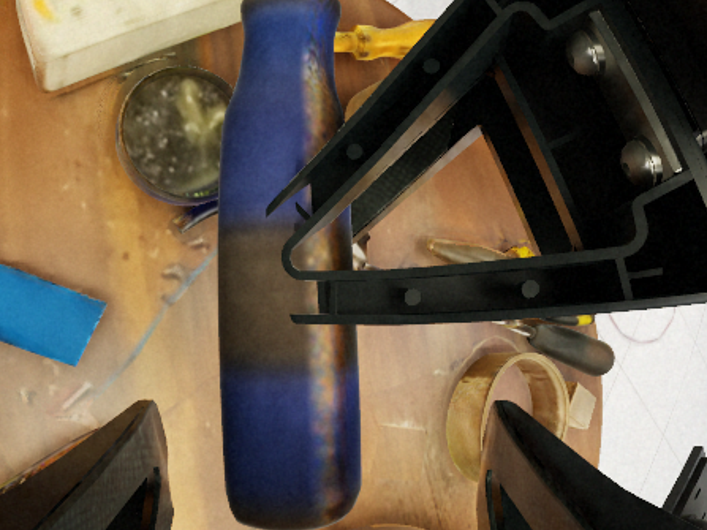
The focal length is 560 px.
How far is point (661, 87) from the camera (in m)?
0.07
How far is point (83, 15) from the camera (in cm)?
22.0
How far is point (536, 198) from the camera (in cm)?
12.1
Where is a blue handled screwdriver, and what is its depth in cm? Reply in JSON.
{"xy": [269, 415], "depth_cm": 9.0}
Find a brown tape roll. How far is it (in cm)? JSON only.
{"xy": [492, 364], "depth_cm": 32.1}
